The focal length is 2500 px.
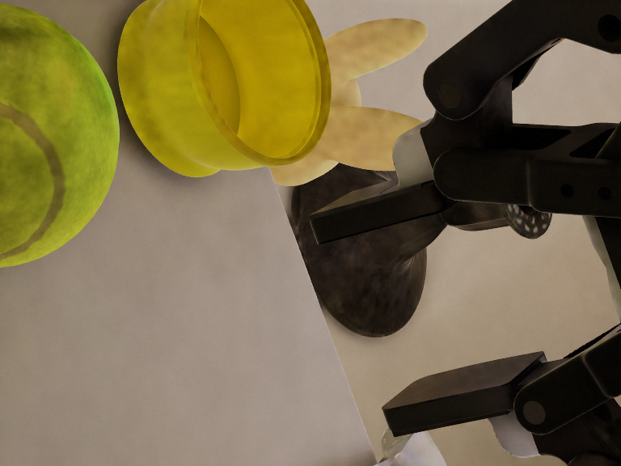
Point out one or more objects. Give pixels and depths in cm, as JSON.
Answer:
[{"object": "yellow cup", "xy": [258, 81], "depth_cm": 72.1}]

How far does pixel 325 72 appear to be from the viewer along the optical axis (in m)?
0.711

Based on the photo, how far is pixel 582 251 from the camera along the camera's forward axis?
1279mm

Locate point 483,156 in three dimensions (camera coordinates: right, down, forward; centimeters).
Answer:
(3.8, -1.7, 55.7)

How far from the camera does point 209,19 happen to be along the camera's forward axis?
718 mm

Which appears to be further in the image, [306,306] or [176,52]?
[306,306]

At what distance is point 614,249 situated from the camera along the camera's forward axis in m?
0.548

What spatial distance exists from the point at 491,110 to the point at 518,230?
0.506m

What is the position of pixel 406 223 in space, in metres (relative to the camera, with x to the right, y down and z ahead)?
(0.042, -0.004, 1.100)

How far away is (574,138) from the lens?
561 mm

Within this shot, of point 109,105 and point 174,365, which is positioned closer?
point 109,105

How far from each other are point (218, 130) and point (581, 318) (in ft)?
2.034

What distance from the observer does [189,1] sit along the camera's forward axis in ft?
2.210

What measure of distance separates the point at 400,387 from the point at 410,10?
0.188m

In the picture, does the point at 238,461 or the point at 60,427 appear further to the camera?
the point at 238,461

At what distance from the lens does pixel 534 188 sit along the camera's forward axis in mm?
548

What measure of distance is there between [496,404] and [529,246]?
66.6 centimetres

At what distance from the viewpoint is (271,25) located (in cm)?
71.5
